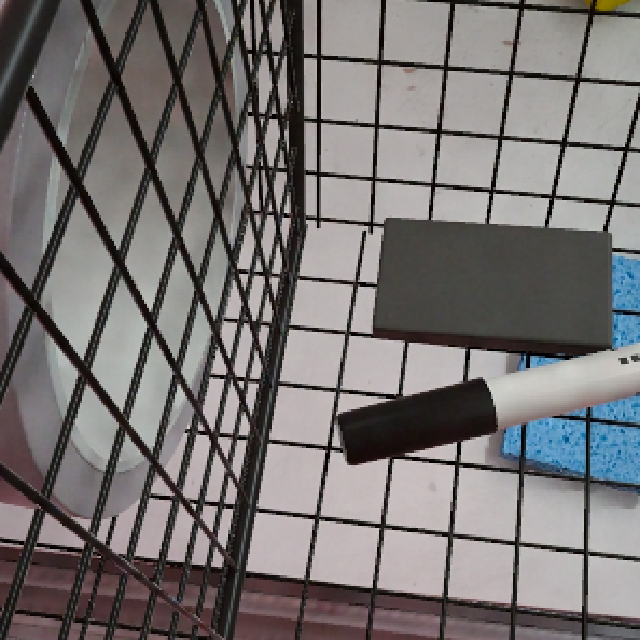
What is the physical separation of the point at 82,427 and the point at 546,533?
0.310 metres

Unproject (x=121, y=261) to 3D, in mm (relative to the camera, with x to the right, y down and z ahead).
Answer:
(-19, -6, 81)

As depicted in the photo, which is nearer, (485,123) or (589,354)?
(589,354)

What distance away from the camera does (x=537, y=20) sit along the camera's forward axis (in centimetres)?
49.9

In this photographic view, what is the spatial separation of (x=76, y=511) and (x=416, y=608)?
1.121 feet

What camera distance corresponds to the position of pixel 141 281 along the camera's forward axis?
168mm

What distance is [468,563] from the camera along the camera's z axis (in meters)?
0.396

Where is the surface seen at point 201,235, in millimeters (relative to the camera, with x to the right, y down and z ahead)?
(-24, -17, 167)

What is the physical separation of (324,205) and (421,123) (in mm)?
77

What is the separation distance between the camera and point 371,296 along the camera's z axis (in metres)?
0.448

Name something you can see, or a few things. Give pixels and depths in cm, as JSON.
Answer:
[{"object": "dark grey small box", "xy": [548, 298], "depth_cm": 16.4}]

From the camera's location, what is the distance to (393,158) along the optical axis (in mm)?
476

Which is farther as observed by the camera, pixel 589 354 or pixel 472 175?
pixel 472 175

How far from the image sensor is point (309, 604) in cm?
41.5

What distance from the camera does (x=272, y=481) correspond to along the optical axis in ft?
1.372

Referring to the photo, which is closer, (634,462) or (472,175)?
(634,462)

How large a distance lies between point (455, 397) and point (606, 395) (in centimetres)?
2.9

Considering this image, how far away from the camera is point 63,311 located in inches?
6.55
